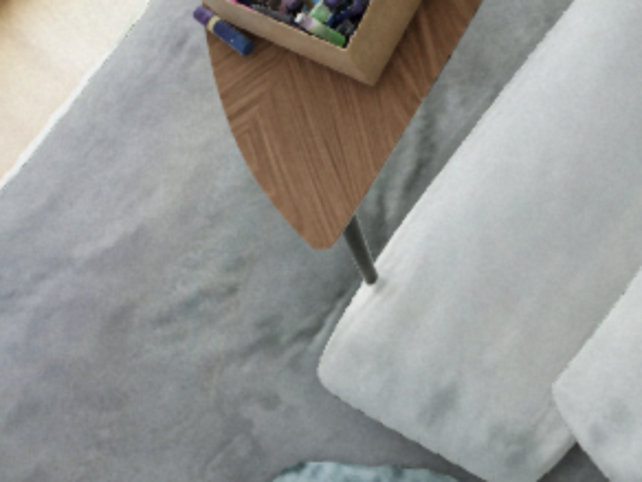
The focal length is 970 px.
Would you say the spot at (216, 313) sits under 0.9 m away from the camera? no
Distance from the spot at (104, 174) to the spot at (467, 249)? 0.69 m
Give the 3D distance separating the spot at (216, 313) and the spot at (403, 326). 0.36 m
